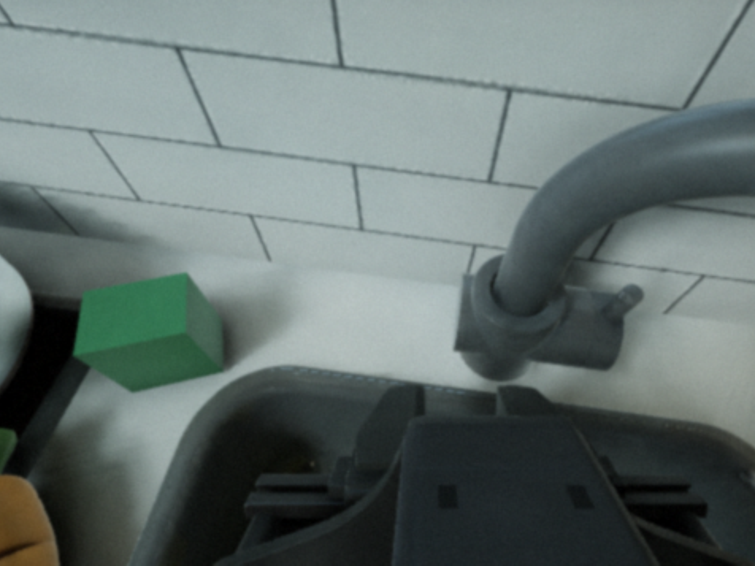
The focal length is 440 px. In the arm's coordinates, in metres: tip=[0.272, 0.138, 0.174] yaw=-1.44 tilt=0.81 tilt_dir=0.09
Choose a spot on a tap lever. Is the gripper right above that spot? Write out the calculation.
Tap lever: pixel (605, 338)
Where the gripper would land: (440, 469)
Gap right in the picture ≈ 0.057 m
Gap up in the picture ≈ 0.031 m
Picture right, in the arm's axes = (cos(yaw), sin(yaw)) = (cos(-1.44), sin(-1.44)) = (0.130, -0.991)
Picture up, in the arm's axes = (-sin(yaw), cos(yaw)) = (0.991, 0.130)
Move = gap right × picture right + gap up × picture up = 0.057 × (0.130, -0.991) + 0.031 × (0.991, 0.130) = (0.038, -0.052) m
Goal = tip + move = (0.272, 0.138) + (0.038, -0.052) = (0.310, 0.086) m
Length of the move = √(0.038² + (-0.052)²) = 0.064 m
Lined up (within 0.02 m)? 0.064 ≥ 0.02, so no
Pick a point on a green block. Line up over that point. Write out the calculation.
Green block: pixel (187, 332)
Where the gripper would land: (440, 469)
Gap right in the picture ≈ -0.096 m
Gap up in the picture ≈ 0.031 m
Picture right, in the arm's axes = (cos(yaw), sin(yaw)) = (cos(-1.44), sin(-1.44)) = (0.130, -0.991)
Picture up, in the arm's axes = (-sin(yaw), cos(yaw)) = (0.991, 0.130)
Move = gap right × picture right + gap up × picture up = -0.096 × (0.130, -0.991) + 0.031 × (0.991, 0.130) = (0.018, 0.099) m
Goal = tip + move = (0.272, 0.138) + (0.018, 0.099) = (0.290, 0.237) m
Length of the move = √(0.018² + 0.099²) = 0.101 m
Lined up already (within 0.02 m)? 0.101 ≥ 0.02, so no
